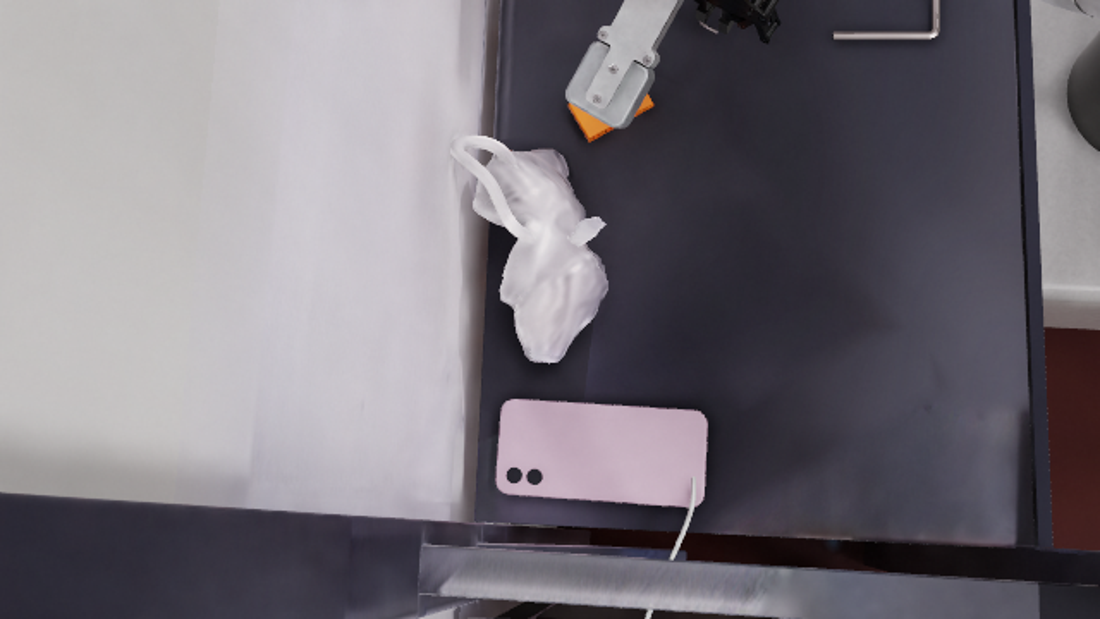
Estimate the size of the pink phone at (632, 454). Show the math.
True span ≈ 15.1 cm
Edges: (498, 446), (706, 459)
Span in pixels = √((706 - 498)² + (459 - 446)²) = 208 px
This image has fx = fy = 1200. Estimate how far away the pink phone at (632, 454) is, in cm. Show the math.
Distance from the camera = focal length × true span / span in pixels = 1200 × 15.1 / 208 = 87.1 cm
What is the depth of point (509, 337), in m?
0.901
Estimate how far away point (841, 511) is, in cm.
85.3
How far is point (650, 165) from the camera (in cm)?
91.2
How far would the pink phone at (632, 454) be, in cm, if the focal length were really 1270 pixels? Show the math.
Distance from the camera = focal length × true span / span in pixels = 1270 × 15.1 / 208 = 92.2 cm
